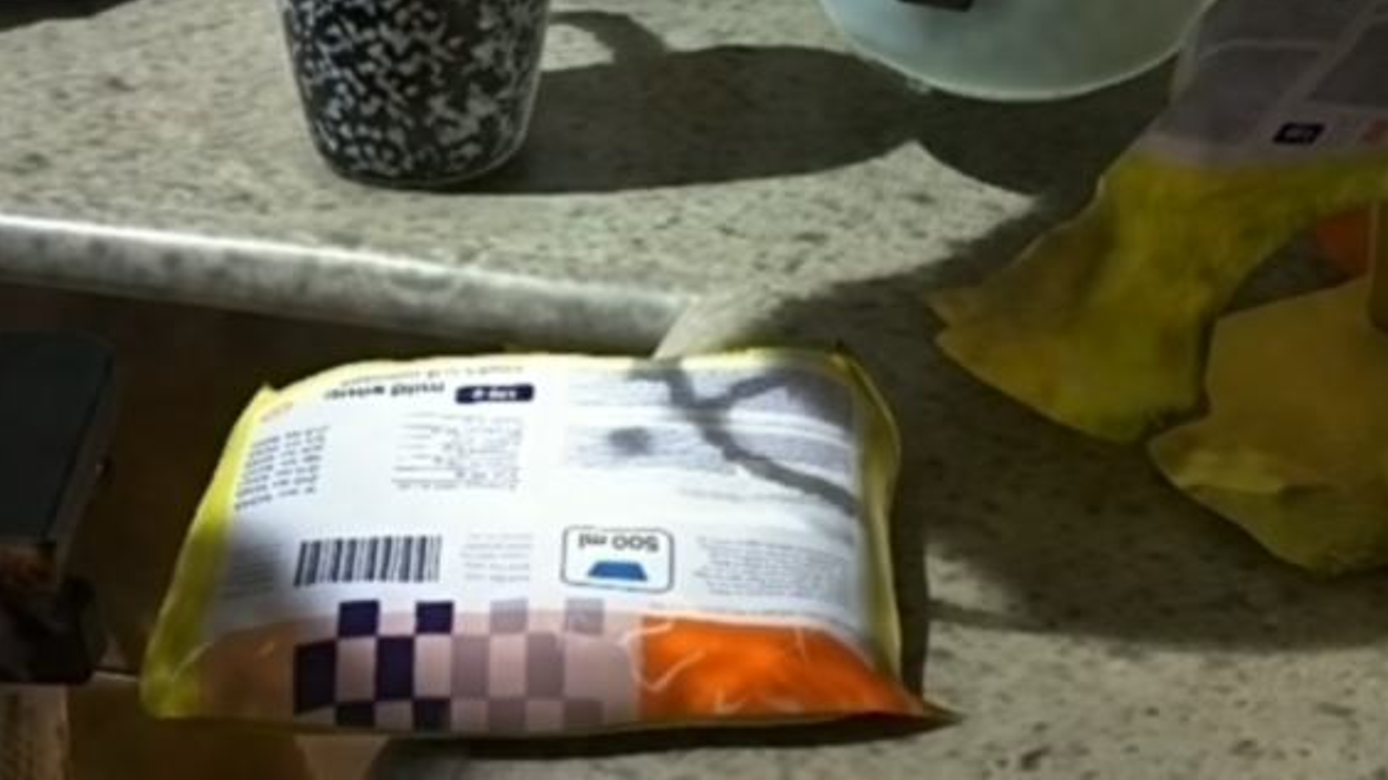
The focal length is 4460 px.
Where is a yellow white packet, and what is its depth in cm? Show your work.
Position in the image: (328, 613)
Endpoints: (177, 560), (888, 530)
Apparent span = sqrt((888 - 177)**2 + (560 - 530)**2) = 712 px
Physical span ~ 15.7 cm
Depth = focal length * physical span / apparent span = 4460 * 15.7 / 712 = 98.3 cm
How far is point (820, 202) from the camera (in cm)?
121.2
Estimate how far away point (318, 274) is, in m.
1.188
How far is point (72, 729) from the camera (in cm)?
130.8
